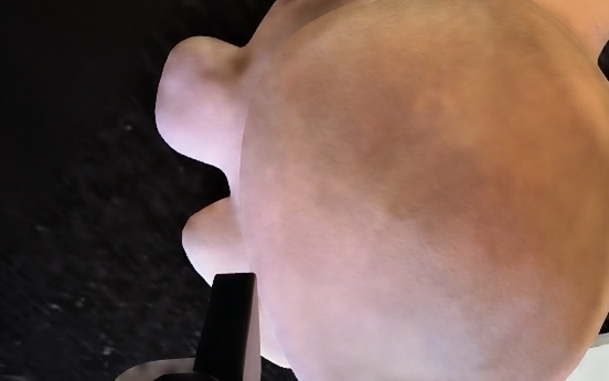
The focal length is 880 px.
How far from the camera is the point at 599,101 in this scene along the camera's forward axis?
197mm

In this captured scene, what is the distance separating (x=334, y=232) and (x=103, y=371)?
0.164 metres

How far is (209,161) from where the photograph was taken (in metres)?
0.270

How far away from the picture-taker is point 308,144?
0.199m

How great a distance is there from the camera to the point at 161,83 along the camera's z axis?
0.893ft

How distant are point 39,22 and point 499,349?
0.177 meters

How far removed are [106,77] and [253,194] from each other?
0.307ft

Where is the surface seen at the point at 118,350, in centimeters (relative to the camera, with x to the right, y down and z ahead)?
(-6.8, 5.9, 32.2)

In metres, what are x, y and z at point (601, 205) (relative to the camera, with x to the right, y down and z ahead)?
(0.067, 0.003, 0.193)

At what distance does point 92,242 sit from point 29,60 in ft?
0.210

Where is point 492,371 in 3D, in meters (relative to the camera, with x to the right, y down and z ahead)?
(0.044, 0.042, 0.199)

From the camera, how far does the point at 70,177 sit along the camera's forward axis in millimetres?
300

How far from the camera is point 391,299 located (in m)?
0.193

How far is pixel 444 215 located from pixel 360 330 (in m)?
0.038

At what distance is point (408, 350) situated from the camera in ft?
0.658

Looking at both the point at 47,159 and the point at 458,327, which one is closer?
the point at 458,327

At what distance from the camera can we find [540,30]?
200 mm

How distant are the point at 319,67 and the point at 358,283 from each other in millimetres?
51

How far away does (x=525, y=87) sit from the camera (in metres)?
0.187
